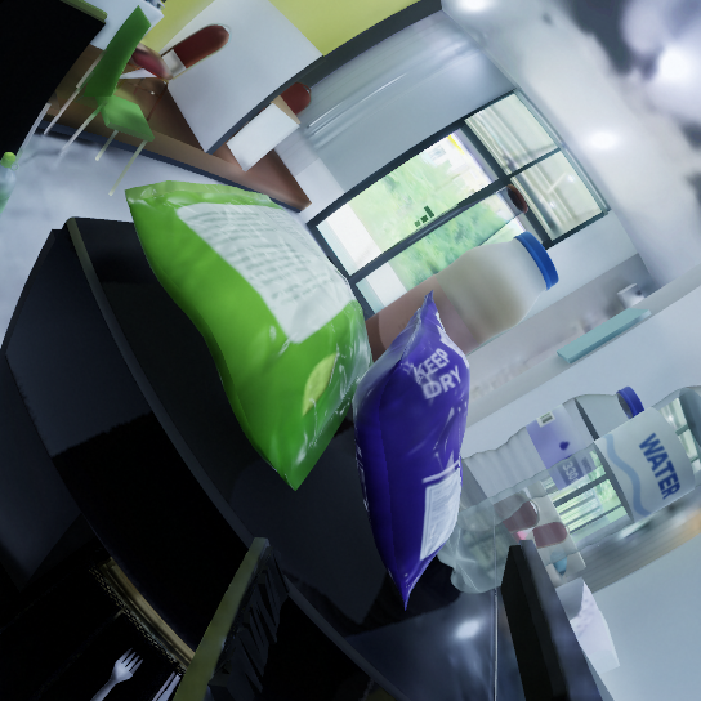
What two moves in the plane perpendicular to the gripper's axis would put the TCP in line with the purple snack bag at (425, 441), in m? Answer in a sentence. It's 0.01 metres to the right and 0.01 metres up in the gripper's frame.
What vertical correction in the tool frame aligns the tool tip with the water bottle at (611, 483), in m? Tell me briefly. Shift 0.04 metres down.
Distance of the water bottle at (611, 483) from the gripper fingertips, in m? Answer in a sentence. The straight-line distance between the gripper tips and the water bottle at (611, 483) is 0.16 metres.
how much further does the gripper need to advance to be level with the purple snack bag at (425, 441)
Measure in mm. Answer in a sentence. In the gripper's forward direction, the gap from the tips to the purple snack bag at (425, 441) measures 59 millimetres.
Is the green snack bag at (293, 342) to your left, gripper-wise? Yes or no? yes
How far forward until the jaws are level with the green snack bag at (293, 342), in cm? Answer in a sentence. To be level with the green snack bag at (293, 342), the gripper must still advance 5 centimetres.
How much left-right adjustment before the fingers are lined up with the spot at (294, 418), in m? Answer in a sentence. The lateral offset of the spot at (294, 418) from the gripper fingertips is 0.03 metres to the left.
